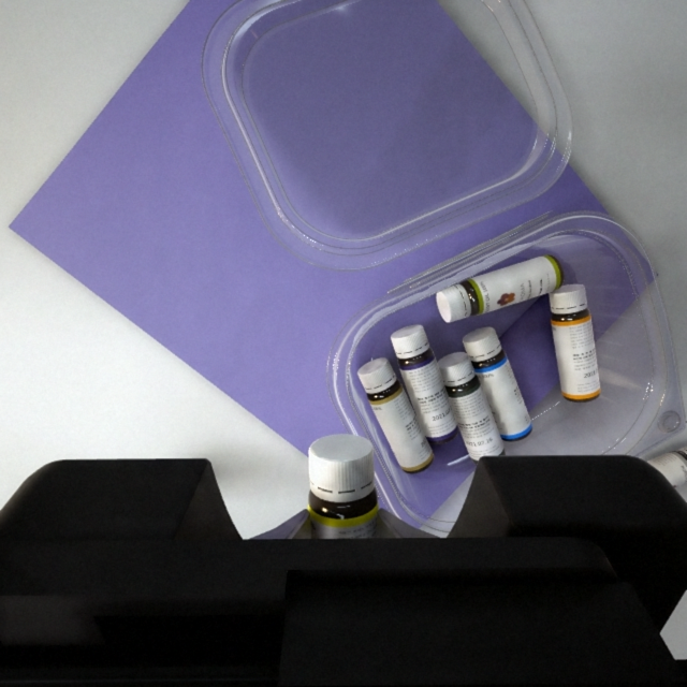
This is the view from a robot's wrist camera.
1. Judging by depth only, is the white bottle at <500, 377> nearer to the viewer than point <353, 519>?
no
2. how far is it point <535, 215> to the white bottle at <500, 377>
Best guess: 109mm.
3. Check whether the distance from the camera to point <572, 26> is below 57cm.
yes
